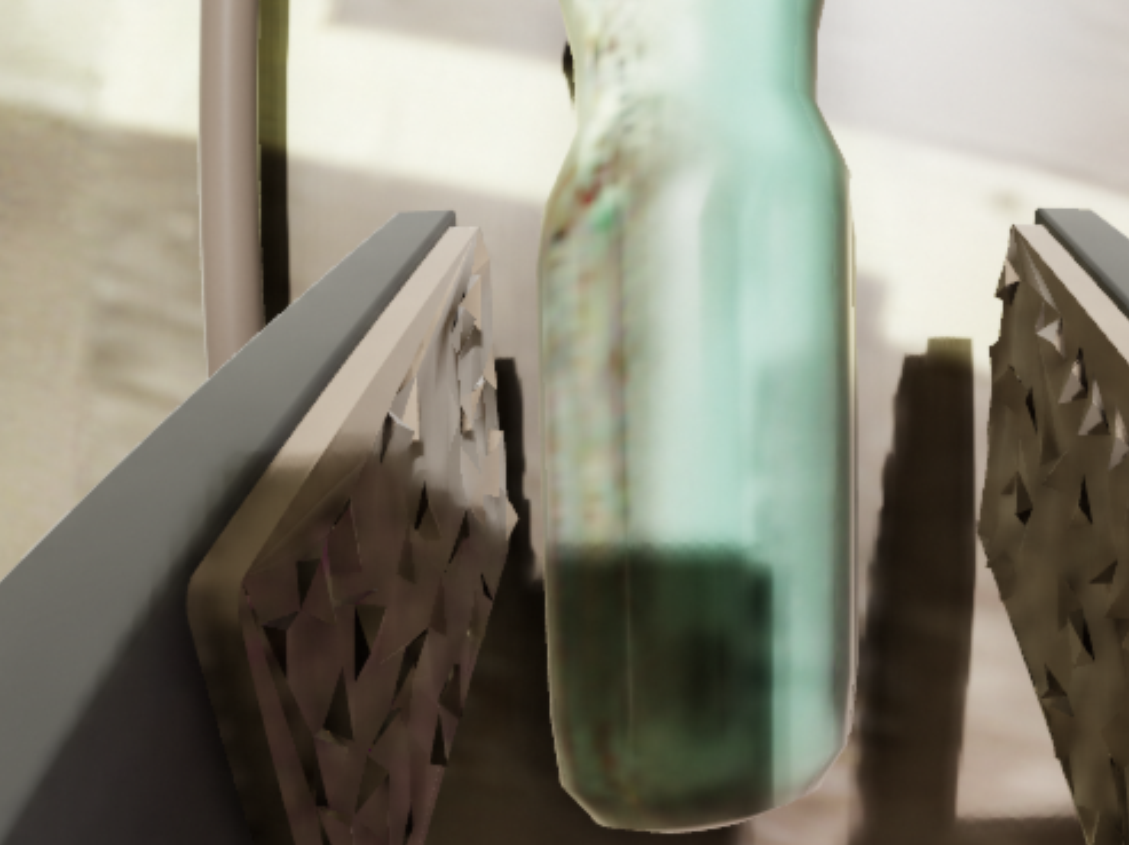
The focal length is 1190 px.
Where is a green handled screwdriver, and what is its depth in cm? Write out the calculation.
Pixel: (749, 269)
Endpoints: (547, 198), (849, 193)
Size in the image = √((849 - 547)² + (198 - 193)²) = 302 px
Actual size ≈ 2.3 cm
Depth = focal length · actual size / size in the image = 1190 · 2.3 / 302 = 9.1 cm
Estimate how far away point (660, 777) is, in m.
0.089
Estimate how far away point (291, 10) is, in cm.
10.4
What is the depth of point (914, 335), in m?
0.107
